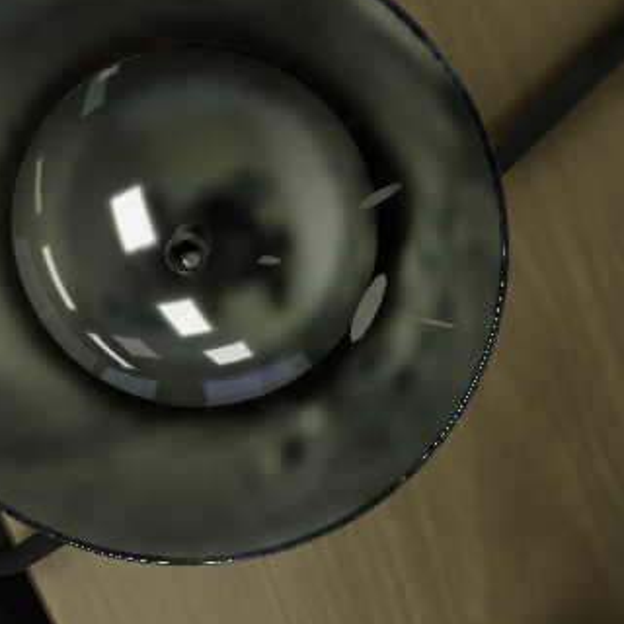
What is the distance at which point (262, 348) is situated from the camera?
0.18 meters

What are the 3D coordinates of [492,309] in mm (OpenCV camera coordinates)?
(23, 0, 162)

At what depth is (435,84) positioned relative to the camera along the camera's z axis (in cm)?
15.7

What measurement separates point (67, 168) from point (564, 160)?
0.27m

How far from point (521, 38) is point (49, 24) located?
0.27 m

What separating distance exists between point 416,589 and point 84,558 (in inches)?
4.55

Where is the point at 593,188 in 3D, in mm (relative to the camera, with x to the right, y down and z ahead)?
(92, -41, 416)

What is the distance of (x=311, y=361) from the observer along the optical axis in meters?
0.18

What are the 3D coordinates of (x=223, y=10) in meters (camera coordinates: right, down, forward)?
(-0.011, -0.039, 0.167)

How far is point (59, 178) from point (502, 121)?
25.8cm

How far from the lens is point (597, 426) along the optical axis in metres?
0.43

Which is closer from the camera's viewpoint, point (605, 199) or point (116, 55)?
point (116, 55)

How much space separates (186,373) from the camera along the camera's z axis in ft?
0.59

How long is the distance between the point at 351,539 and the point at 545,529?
0.222 ft

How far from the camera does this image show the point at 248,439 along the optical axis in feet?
0.60

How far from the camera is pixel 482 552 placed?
1.462 feet

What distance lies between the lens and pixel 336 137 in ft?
0.57

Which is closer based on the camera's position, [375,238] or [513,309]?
[375,238]

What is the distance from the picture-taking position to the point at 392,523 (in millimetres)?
442

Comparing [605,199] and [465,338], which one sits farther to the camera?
[605,199]
